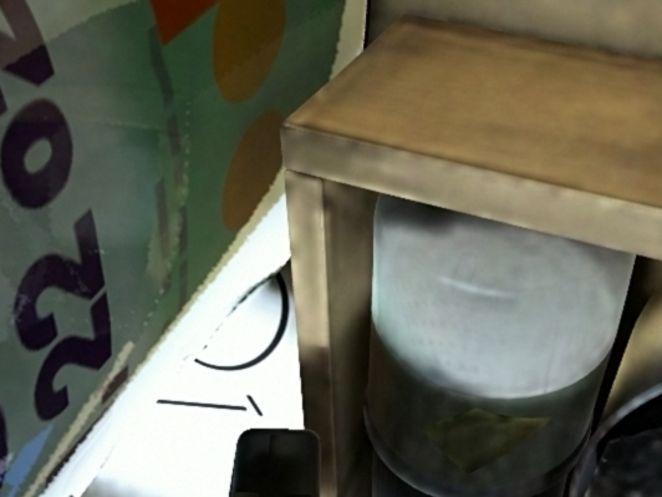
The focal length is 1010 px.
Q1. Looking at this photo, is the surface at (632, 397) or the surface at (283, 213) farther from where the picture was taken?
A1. the surface at (283, 213)

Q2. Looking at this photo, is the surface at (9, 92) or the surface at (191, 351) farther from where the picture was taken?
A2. the surface at (191, 351)

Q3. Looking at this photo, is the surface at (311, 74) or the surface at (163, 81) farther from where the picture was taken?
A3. the surface at (311, 74)

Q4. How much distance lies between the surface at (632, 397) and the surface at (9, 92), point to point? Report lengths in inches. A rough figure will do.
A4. 4 inches

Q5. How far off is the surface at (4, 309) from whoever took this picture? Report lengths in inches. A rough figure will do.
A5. 4 inches

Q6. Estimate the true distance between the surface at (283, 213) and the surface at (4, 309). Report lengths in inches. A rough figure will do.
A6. 3 inches

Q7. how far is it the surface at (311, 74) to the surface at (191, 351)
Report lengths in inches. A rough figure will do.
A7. 2 inches

